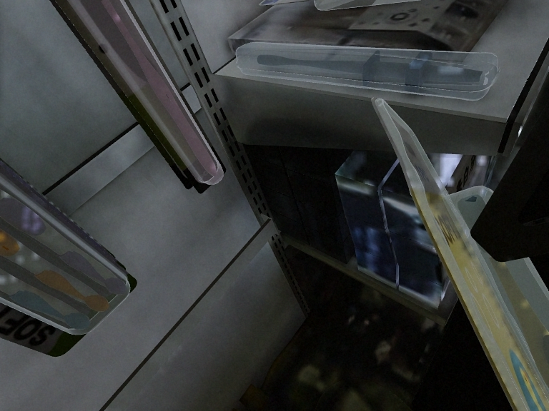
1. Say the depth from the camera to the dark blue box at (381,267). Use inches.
About 16.1 inches from the camera.
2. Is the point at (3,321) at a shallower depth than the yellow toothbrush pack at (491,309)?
no
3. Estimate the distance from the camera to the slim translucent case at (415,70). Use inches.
7.8 inches, roughly.
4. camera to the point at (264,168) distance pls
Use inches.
That's 16.4 inches.
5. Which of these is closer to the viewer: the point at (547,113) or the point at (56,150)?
The point at (547,113) is closer.
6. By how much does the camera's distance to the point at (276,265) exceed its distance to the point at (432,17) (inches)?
That's about 13.9 inches.
